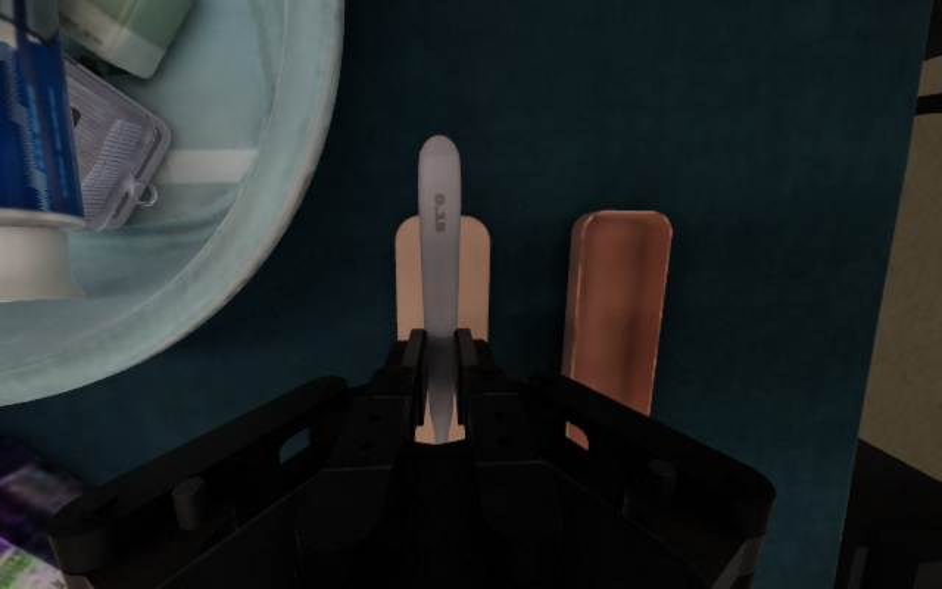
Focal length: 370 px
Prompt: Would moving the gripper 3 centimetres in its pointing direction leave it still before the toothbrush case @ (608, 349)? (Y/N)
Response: Y

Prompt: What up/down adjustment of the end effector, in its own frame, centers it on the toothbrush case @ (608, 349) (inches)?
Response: It's 1.0 inches down in the gripper's frame.

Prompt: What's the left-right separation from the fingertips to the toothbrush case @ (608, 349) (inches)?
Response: Approximately 3.8 inches right.

